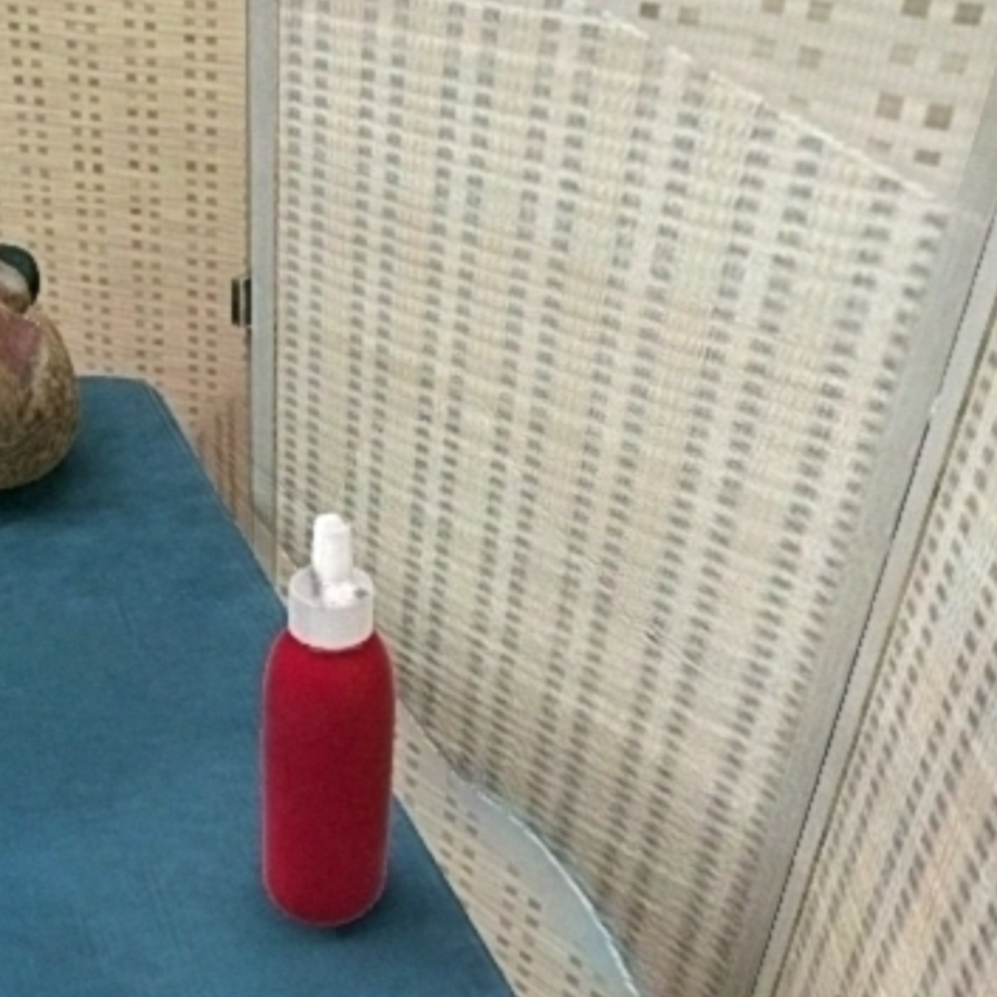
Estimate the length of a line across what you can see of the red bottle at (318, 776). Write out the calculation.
Real span ≈ 5.2 cm
Edge pixels: (263, 776), (392, 776)
Span in pixels = 392 - 263 = 129 px
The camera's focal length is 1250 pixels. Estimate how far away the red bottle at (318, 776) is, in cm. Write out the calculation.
Distance = focal length * real span / span in pixels = 1250 * 5.2 / 129 = 50.4 cm
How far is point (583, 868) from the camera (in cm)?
86.8
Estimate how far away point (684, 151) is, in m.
0.626
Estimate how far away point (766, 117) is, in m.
0.592
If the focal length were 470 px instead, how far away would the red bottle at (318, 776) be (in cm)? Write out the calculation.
Distance = focal length * real span / span in pixels = 470 * 5.2 / 129 = 18.9 cm
